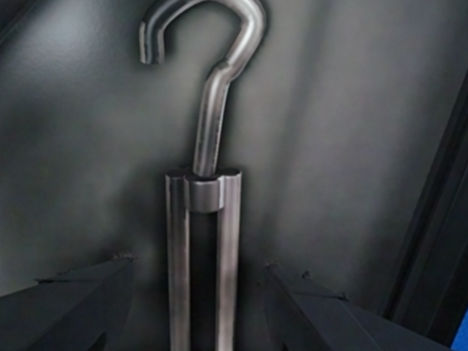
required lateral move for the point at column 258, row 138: right
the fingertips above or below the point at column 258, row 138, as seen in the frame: below
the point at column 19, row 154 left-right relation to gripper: left
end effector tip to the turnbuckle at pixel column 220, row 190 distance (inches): 1
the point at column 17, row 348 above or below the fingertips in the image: below
